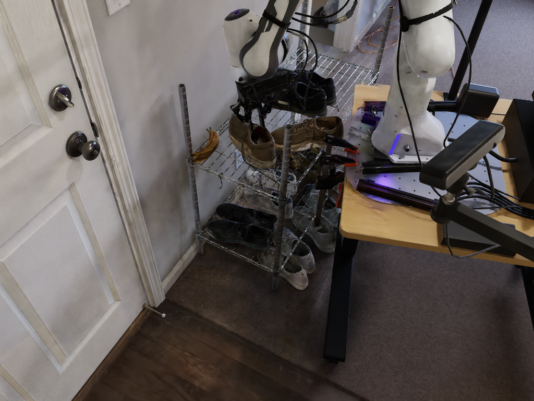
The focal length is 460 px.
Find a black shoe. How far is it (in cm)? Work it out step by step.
Location: (230, 234)
Edge pixels: (206, 226), (268, 239)
Apparent span = √((268 - 206)² + (239 - 226)²) = 63 px
Real span ≈ 27.5 cm
Depth = focal length × real span / apparent span = 460 × 27.5 / 63 = 200.8 cm
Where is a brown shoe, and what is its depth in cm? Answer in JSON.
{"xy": [255, 145], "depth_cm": 160.2}
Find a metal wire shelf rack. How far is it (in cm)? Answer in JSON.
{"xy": [277, 255], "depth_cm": 177.5}
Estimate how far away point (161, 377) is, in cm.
172.3
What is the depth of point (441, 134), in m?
1.292
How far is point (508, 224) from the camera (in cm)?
116.8
